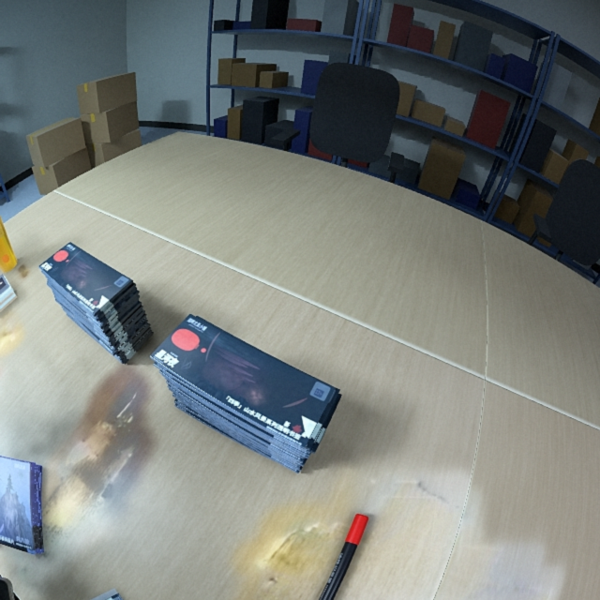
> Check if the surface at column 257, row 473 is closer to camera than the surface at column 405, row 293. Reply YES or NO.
YES
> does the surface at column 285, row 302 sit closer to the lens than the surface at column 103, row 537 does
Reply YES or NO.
NO
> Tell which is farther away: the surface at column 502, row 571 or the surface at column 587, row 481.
the surface at column 587, row 481
